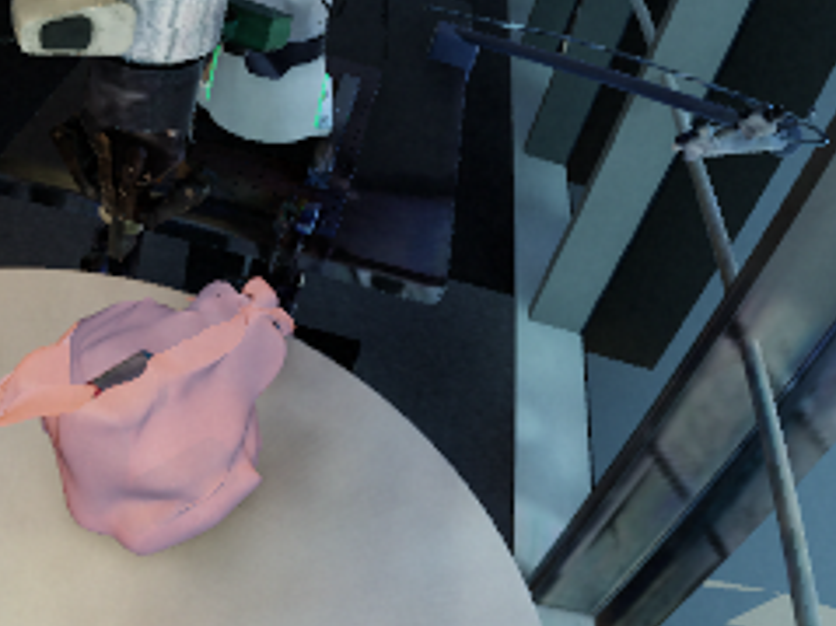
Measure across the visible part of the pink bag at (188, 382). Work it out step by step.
Actual span ≈ 22.9 cm
Opposite edges: (63, 491), (276, 307)
Span in the image = √((276 - 63)² + (491 - 307)²) = 281 px
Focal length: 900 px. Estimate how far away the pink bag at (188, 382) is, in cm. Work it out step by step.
Depth = focal length × actual span / span in the image = 900 × 22.9 / 281 = 73.3 cm
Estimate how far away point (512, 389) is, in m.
2.492
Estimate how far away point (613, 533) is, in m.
1.783
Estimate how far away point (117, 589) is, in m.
0.703
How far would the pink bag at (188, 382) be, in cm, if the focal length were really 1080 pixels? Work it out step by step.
Depth = focal length × actual span / span in the image = 1080 × 22.9 / 281 = 88.0 cm
